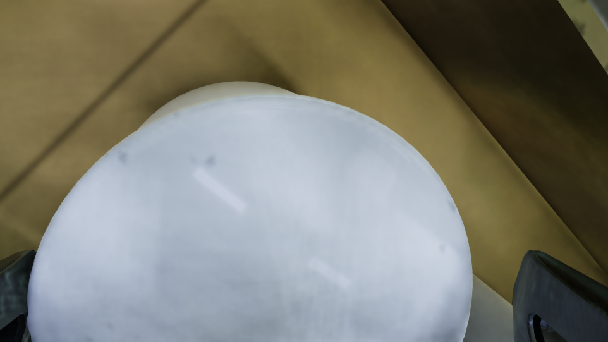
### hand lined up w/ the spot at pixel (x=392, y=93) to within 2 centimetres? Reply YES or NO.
NO

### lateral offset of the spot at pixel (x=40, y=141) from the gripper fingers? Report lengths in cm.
Left: 8.0 centimetres

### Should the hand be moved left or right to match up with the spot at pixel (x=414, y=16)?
Right

